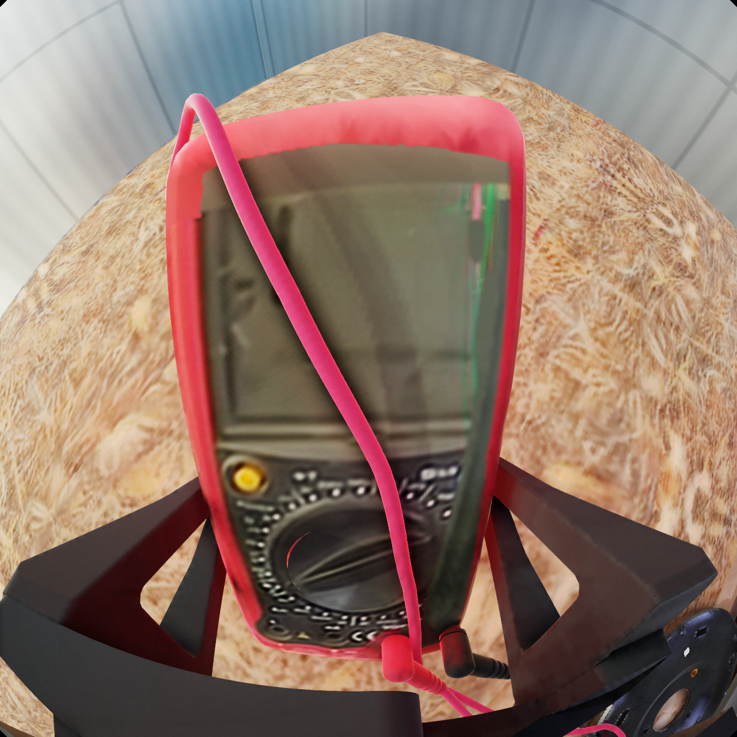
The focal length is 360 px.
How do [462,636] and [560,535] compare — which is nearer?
[560,535]

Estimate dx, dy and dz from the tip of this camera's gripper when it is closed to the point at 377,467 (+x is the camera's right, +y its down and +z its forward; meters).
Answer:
(0.006, -0.014, -0.042)

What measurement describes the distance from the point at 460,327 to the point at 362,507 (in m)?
0.046

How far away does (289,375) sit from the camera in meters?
0.071

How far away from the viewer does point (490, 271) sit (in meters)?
0.066

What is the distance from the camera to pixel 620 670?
36 mm

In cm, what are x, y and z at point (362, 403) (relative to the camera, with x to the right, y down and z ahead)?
(-0.1, 0.7, 7.2)

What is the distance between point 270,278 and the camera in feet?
0.185

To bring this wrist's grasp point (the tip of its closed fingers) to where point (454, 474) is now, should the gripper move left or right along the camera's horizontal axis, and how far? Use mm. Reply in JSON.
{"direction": "right", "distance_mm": 23}

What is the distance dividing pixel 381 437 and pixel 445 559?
0.041m

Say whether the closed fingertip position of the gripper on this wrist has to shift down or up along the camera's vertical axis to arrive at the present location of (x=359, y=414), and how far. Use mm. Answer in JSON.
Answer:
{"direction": "up", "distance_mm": 25}

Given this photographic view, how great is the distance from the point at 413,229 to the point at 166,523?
0.263 ft

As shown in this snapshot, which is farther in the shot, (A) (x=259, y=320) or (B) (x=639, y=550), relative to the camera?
(A) (x=259, y=320)

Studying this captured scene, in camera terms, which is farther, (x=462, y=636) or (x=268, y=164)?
(x=462, y=636)

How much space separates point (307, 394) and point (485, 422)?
0.126ft

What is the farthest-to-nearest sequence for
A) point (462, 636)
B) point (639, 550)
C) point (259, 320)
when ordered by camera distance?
point (462, 636)
point (259, 320)
point (639, 550)

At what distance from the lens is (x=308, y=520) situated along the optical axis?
7.9cm

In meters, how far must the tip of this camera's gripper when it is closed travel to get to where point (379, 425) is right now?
0.044

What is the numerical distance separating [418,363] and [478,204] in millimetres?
34

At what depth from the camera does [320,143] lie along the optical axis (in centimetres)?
6.0

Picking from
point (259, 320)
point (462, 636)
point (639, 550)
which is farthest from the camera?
point (462, 636)

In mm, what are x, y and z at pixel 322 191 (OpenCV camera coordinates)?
(-9, -34, 63)

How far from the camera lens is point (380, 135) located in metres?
0.060

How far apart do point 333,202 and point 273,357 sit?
1.29 inches

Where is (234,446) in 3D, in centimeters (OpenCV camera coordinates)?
(-3.0, 1.7, 7.5)

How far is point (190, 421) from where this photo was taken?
0.074 metres

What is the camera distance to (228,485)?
0.077 m
